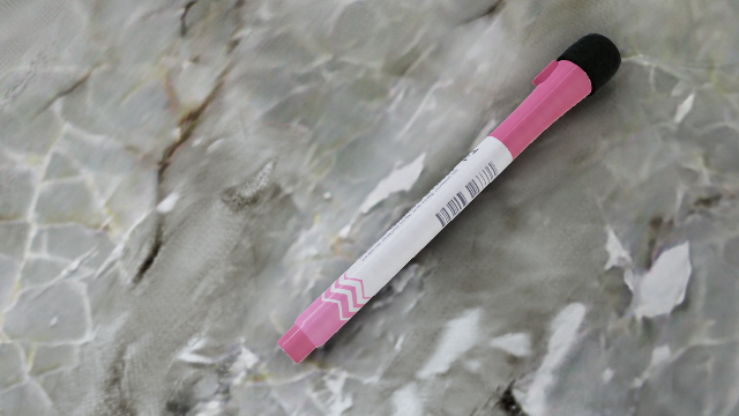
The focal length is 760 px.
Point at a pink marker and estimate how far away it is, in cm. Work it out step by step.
Location: (341, 297)
Opposite edges: (287, 353), (503, 144)
Size in pixels = sqrt((503 - 287)^2 + (353 - 144)^2) = 301 px
Real size ≈ 8.9 cm
Distance = focal length * real size / size in pixels = 760 * 8.9 / 301 = 22.5 cm
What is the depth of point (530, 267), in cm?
23.0
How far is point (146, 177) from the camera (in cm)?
24.7
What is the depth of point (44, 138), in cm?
25.4
